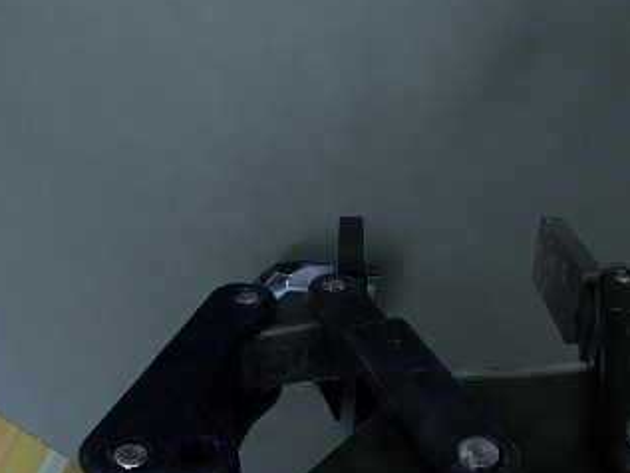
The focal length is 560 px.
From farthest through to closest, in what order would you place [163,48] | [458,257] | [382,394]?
[458,257] → [163,48] → [382,394]

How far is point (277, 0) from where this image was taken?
9.06 inches

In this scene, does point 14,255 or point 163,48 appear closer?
point 163,48

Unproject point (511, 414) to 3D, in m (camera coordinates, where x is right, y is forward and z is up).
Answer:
(0.031, 0.086, -0.030)

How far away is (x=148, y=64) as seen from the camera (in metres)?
0.24

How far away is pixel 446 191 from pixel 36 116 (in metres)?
0.21

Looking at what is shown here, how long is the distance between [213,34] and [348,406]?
0.19 metres

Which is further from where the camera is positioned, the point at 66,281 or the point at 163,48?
the point at 66,281

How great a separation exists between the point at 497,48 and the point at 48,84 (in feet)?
0.71

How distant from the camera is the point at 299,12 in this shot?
9.12 inches

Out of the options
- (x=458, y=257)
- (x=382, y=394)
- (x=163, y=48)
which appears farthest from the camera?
(x=458, y=257)

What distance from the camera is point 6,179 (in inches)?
10.63

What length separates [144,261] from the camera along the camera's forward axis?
0.929 ft

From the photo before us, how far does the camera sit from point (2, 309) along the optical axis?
0.994 ft

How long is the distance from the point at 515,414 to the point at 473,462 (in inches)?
0.80

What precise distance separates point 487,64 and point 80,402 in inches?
11.94

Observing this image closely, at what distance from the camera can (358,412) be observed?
102 millimetres

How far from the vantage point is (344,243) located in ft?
0.48

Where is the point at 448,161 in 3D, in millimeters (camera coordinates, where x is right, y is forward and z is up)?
(62, 255, 34)

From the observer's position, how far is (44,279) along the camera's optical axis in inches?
11.50

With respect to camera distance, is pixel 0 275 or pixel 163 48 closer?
pixel 163 48

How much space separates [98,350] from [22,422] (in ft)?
0.33

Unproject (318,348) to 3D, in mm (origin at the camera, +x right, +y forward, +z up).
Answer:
(1, 120, -24)
